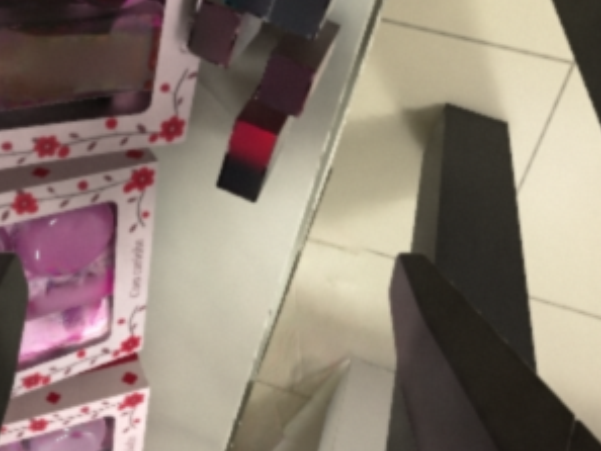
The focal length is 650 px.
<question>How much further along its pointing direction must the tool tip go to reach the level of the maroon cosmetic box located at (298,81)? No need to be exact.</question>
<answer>0.19 m</answer>
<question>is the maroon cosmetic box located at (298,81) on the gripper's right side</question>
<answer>yes</answer>
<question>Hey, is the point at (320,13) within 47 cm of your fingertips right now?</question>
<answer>yes</answer>
